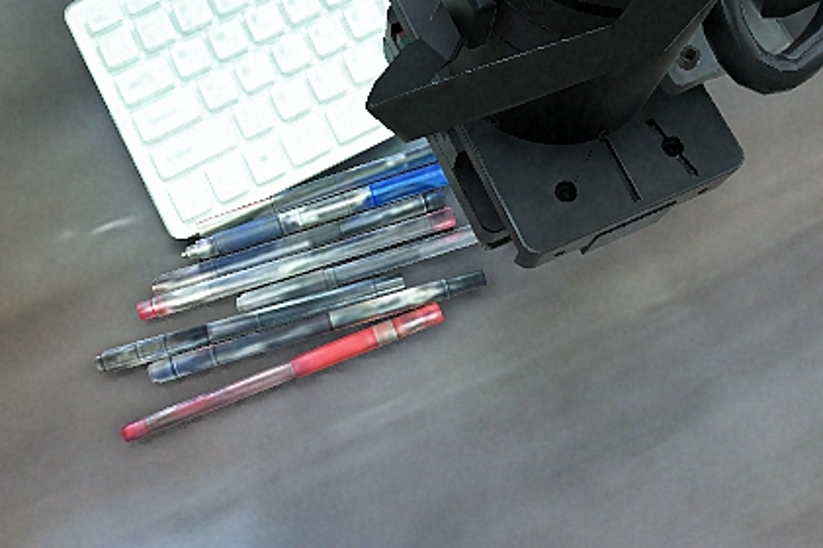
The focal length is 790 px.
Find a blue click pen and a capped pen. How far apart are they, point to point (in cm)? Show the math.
Blue click pen: at (204, 249), depth ≈ 36.2 cm
Capped pen: at (225, 329), depth ≈ 35.2 cm
Offset in the image plane ≈ 3.8 cm
Depth offset = 36.2 − 35.2 = 1.0 cm
Straight-line distance = √(offset in the image plane² + depth offset²) = √(3.8² + 1.0²) = 3.9 cm
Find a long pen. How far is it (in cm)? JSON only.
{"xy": [366, 173], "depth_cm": 36.7}
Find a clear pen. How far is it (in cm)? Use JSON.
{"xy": [253, 298], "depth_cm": 35.5}
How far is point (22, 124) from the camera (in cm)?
38.8
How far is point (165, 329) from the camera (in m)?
0.36
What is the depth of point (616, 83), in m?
0.17
